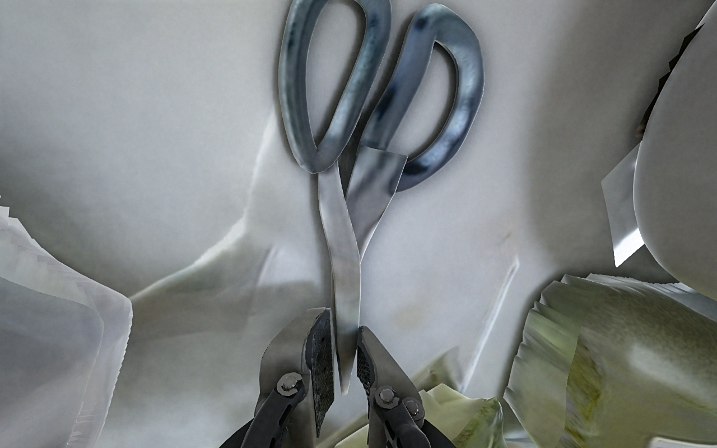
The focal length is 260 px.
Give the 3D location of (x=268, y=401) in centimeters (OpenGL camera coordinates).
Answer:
(-2.9, -5.8, -8.5)

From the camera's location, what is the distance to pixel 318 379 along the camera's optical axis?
0.118 metres

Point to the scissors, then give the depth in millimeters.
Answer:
[343,228], 117 millimeters

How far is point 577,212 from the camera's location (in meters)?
0.156

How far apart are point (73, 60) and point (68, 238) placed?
0.241 feet

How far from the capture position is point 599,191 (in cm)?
15.3

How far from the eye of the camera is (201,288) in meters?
0.135

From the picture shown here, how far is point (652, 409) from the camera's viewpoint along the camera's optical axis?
0.139 m

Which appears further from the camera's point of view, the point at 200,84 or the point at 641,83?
the point at 641,83

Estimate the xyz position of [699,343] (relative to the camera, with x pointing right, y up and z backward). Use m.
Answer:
(0.178, -0.062, -0.136)

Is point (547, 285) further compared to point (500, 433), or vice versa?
point (547, 285)

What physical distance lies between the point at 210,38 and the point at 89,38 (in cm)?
4.0

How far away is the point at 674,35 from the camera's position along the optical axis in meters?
0.124

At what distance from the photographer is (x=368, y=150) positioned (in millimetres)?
104

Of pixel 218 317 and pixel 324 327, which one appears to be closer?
pixel 324 327

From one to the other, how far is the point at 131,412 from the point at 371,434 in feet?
0.521

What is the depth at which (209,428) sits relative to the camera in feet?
0.577

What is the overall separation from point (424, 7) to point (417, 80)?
2.4 centimetres
